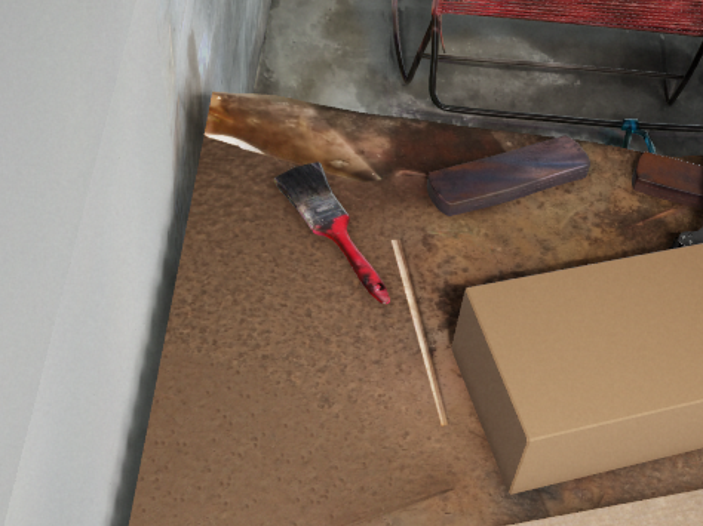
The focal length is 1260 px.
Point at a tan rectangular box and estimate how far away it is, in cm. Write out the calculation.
Location: (565, 403)
Endpoints: (598, 262), (646, 460)
Size in pixels = √((646 − 598)² + (460 − 262)²) = 204 px
Actual size ≈ 22.2 cm
Depth = focal length × actual size ÷ size in pixels = 1260 × 22.2 ÷ 204 = 137.1 cm
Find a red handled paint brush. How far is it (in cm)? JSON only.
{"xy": [310, 187], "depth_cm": 150.7}
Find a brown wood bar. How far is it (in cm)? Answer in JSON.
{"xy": [666, 182], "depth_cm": 158.7}
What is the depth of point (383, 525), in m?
1.300
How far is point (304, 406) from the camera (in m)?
1.361
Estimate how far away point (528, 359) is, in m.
1.296
